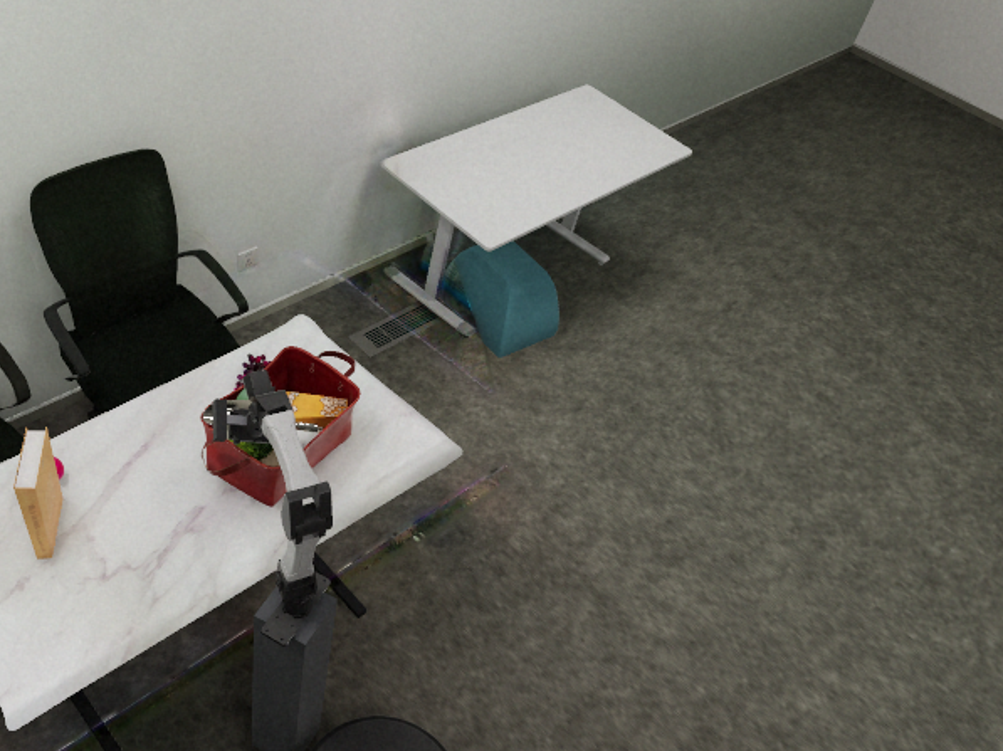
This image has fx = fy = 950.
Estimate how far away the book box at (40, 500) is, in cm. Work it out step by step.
Physical span ≈ 29.5 cm
Endpoints: (25, 434), (52, 554)
Apparent span = √((52 - 25)² + (554 - 434)²) = 123 px
Depth = focal length × physical span / apparent span = 950 × 29.5 / 123 = 227.8 cm
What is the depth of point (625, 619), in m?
3.153
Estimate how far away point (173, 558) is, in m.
2.255
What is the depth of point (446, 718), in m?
2.827
